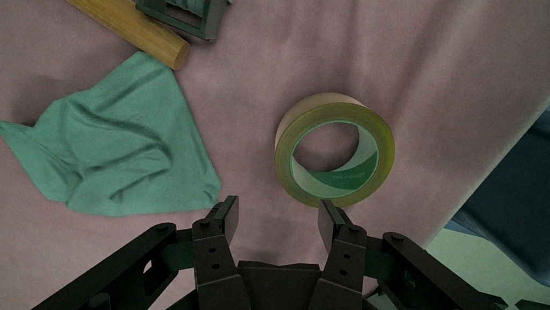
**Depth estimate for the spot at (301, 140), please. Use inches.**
about 9.3 inches

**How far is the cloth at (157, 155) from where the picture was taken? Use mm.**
about 231 millimetres

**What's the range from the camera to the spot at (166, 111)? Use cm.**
about 21.5 centimetres

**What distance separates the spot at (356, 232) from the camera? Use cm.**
about 10.2 centimetres

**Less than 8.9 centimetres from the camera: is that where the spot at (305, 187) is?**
nope

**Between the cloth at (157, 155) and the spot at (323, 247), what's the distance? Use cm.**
about 25.1 centimetres

